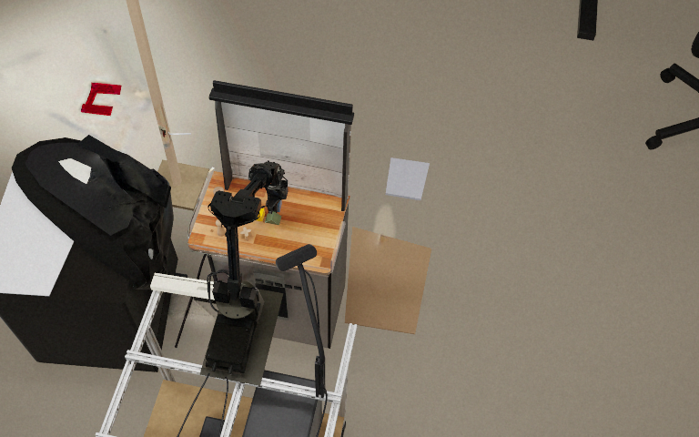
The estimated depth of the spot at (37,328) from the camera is 2.28m.
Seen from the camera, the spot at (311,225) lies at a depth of 2.18m.
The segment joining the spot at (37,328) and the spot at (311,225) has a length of 0.85m.
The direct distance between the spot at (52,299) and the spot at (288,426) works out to 0.72m.
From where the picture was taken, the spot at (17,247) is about 2.18m away.
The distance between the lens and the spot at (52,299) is 2.10m.
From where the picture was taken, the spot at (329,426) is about 1.90m away.
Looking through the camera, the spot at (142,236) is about 2.16m away.
